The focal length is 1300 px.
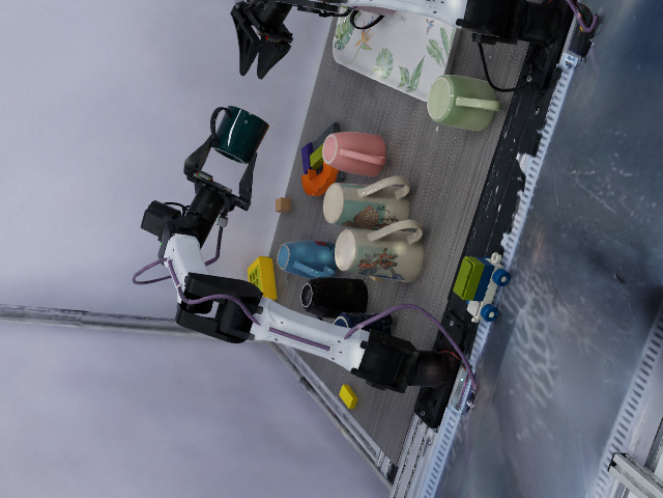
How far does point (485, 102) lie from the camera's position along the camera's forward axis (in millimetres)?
2147

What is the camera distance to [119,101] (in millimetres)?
2661

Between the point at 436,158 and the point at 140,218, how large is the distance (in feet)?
2.452

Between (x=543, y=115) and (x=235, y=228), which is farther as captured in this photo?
(x=235, y=228)

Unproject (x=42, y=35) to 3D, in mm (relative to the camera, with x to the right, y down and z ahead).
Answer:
(-565, -417, 2543)

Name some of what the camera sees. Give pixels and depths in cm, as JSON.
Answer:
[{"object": "light green mug", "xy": [463, 112], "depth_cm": 217.5}, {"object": "beige mug", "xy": [404, 264], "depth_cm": 233.7}, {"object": "dark green mug", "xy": [240, 126], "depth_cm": 244.4}, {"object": "black mug", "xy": [332, 298], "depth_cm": 247.5}, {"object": "toy brick car", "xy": [482, 313], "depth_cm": 212.2}]

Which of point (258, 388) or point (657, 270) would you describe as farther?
point (258, 388)

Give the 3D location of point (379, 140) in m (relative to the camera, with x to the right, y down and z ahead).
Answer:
(0.093, -0.209, 2.507)

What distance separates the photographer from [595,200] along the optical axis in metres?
1.946

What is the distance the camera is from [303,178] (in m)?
2.742

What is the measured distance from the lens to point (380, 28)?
255.4 cm

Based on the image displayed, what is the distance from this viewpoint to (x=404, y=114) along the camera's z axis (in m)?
2.458

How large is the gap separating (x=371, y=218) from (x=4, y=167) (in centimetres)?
77.4

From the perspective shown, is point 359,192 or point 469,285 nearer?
point 469,285

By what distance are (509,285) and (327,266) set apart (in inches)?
23.17

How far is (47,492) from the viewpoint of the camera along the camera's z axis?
2.124 meters

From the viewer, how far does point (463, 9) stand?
2.015m

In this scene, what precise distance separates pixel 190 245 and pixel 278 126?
22.91 inches
